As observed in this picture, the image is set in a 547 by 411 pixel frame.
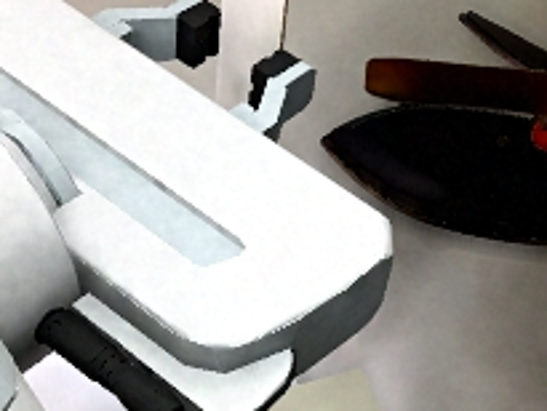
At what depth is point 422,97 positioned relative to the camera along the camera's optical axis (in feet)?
2.668

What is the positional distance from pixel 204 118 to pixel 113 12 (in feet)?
0.225

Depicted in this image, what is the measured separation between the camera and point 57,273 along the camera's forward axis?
28.6 centimetres

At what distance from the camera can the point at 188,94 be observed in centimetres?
33.7

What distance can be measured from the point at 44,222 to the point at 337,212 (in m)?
0.082

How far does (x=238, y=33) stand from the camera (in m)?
0.383

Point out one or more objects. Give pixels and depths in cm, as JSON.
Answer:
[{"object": "black steam iron", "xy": [428, 172], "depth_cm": 85.0}]

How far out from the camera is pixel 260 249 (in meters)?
0.295

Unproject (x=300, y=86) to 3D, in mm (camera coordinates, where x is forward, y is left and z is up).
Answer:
(368, -9, 40)

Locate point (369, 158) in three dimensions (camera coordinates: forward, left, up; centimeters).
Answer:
(86.1, -7.7, 3.7)

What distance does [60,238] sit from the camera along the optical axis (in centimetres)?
28.5

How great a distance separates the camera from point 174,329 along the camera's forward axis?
27.6 cm

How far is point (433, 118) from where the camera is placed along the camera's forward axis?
86.9cm
